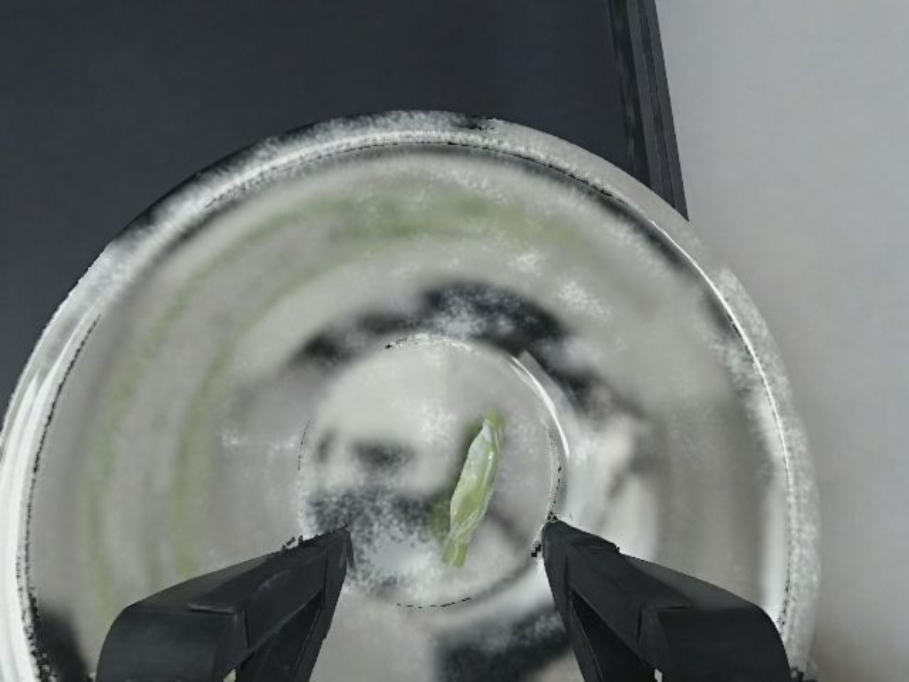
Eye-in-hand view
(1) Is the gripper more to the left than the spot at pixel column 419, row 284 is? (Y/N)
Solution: N
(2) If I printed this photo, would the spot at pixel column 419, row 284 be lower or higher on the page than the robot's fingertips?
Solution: higher
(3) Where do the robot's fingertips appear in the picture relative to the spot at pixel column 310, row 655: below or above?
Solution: above
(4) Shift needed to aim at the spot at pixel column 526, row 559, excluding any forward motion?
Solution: 0.033 metres to the right, 0.050 metres down
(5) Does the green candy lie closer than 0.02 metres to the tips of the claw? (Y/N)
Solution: N
